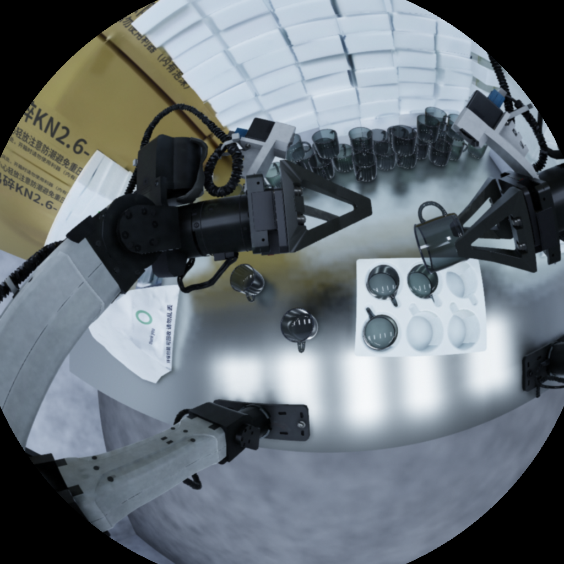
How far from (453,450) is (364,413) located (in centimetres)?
105.6

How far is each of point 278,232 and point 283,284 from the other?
0.887 feet

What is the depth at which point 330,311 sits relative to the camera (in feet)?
1.181

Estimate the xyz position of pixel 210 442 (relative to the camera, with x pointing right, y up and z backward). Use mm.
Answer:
(-83, -184, -185)

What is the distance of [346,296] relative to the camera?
0.357 m

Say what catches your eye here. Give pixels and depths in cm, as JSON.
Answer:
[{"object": "grey glass mug", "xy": [445, 235], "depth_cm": 14.7}, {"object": "white printed bag", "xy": [123, 329], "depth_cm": 44.7}, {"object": "dark glass mug", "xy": [358, 132], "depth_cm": 37.4}]

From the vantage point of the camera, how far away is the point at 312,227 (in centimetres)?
42.2

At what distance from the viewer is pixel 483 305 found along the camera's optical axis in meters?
0.212

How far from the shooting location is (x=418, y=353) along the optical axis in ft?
0.779

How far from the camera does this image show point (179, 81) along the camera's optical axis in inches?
13.37

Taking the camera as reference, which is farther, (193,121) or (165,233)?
(193,121)

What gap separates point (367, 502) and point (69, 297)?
4.844 ft

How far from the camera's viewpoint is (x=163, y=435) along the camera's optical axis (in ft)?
0.549

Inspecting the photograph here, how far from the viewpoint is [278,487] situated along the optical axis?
2.800 ft

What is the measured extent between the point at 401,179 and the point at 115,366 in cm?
102.7

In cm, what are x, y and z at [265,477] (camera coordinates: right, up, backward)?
(-9.9, -119.2, -90.1)

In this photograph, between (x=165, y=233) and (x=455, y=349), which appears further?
(x=455, y=349)
